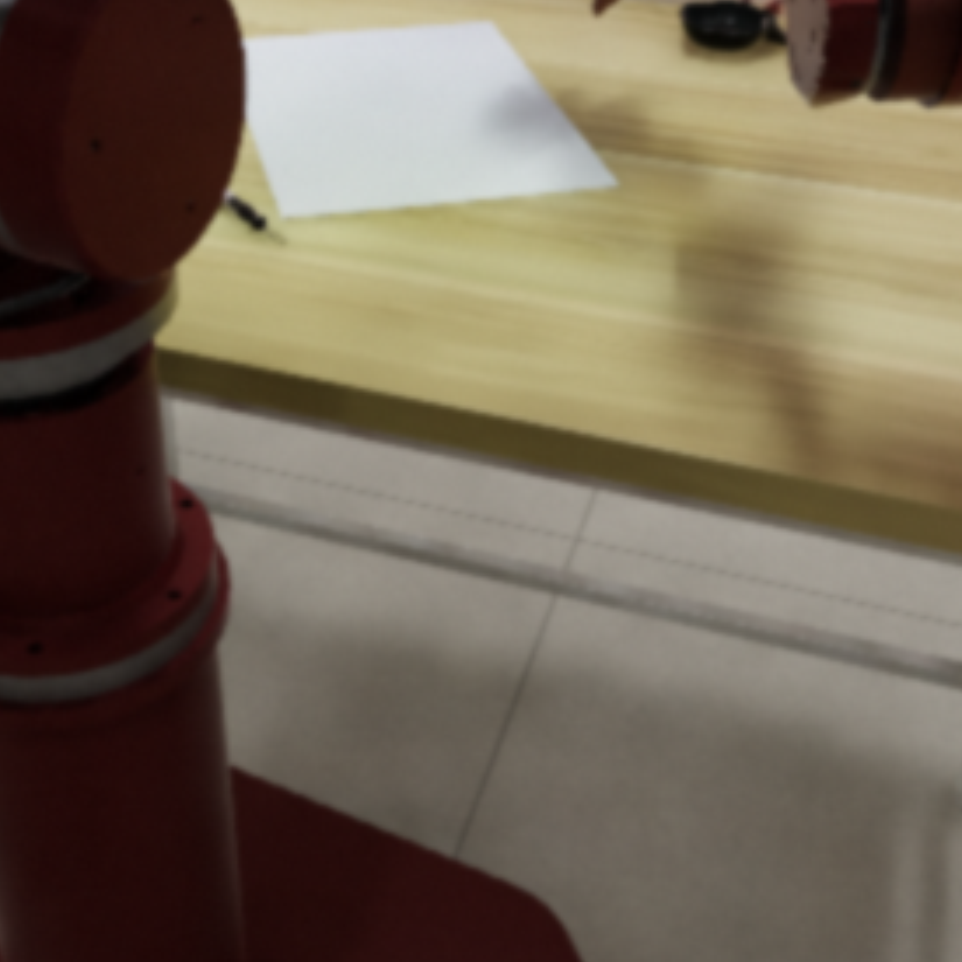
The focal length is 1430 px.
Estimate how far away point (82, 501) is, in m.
0.548
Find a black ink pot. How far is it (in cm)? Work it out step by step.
Pixel: (715, 29)
Edges: (683, 26), (780, 26)
Span in the image = 780 − 683 = 97 px
True span ≈ 7.0 cm
Distance from the camera = focal length × true span ÷ span in the image = 1430 × 7.0 ÷ 97 = 103.2 cm
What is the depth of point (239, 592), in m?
1.667
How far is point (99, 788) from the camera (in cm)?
61.9
